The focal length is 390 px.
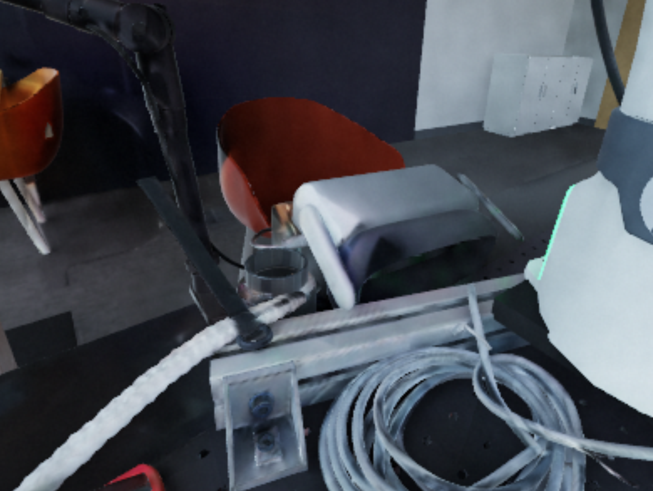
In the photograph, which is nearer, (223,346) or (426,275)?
(223,346)

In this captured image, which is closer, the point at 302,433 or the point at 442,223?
the point at 302,433

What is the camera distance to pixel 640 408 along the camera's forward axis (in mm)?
195

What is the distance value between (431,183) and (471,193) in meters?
0.04

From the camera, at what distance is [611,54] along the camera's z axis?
26.8 centimetres

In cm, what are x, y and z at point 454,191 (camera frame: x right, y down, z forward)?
(13.2, -5.6, 38.4)

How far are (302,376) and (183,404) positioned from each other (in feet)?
0.30

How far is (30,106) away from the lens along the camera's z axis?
1.66 metres

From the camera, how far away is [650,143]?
16.2 cm

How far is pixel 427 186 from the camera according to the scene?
0.38m

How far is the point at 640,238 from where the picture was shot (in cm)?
17.9

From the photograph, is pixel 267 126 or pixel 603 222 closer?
pixel 603 222

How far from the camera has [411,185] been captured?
38.0 cm

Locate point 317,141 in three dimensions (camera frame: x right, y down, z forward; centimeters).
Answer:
(-2.9, -44.2, 161.2)

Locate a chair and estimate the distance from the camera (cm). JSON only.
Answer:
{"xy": [32, 103], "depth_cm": 166.2}

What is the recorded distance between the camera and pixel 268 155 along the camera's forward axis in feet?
5.07

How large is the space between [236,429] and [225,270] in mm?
1678
